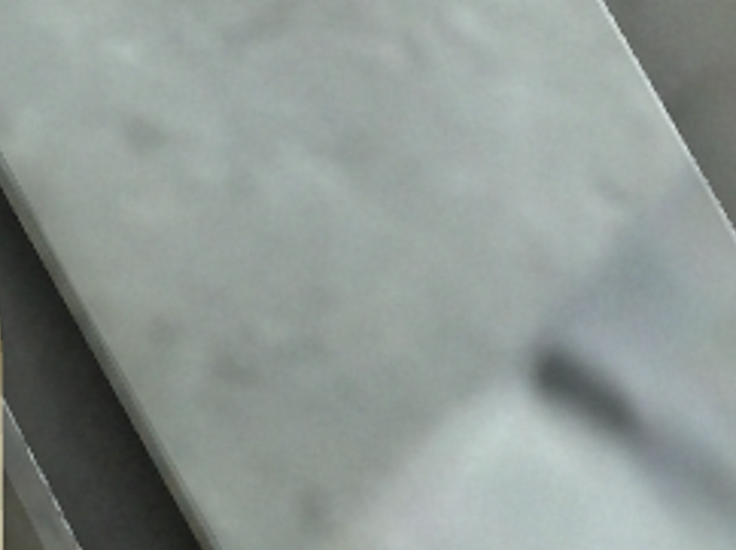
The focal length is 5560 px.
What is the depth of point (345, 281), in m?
0.471
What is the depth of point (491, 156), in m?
0.478
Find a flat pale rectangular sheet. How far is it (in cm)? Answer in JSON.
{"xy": [199, 41], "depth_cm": 48.4}
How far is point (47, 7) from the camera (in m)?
0.485
